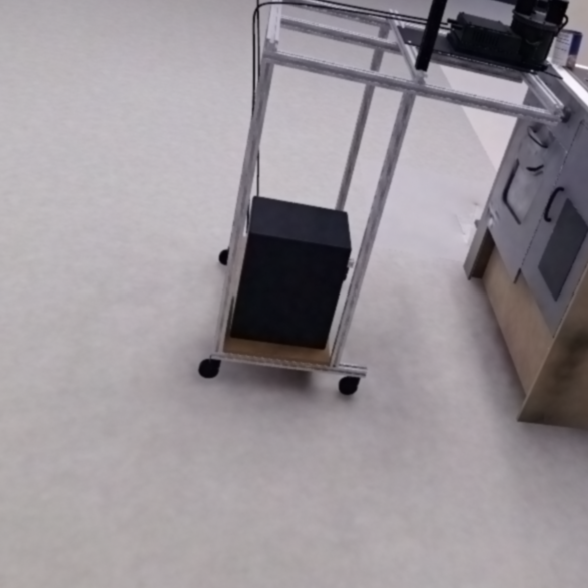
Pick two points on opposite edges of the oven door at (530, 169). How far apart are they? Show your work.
True size: about 29.8 cm
Endpoints: (507, 233), (546, 127)
Apparent size = sqrt((546 - 507)^2 + (233 - 127)^2) = 113 px
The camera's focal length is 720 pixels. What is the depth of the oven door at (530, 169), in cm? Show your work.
Depth = focal length * true size / apparent size = 720 * 29.8 / 113 = 189.9 cm
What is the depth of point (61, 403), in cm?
136.8
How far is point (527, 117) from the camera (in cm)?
129.5
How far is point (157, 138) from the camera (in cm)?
243.5
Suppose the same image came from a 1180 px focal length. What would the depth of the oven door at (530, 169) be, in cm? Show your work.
Depth = focal length * true size / apparent size = 1180 * 29.8 / 113 = 311.2 cm
